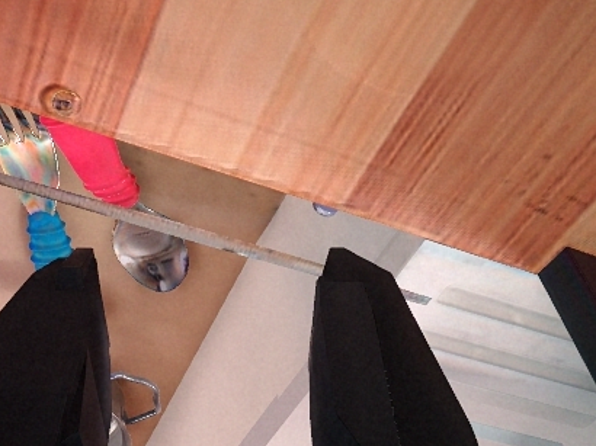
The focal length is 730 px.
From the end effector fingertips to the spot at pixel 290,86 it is 6.2 cm.
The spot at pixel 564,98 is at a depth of 16.6 cm.
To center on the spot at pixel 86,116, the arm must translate left.
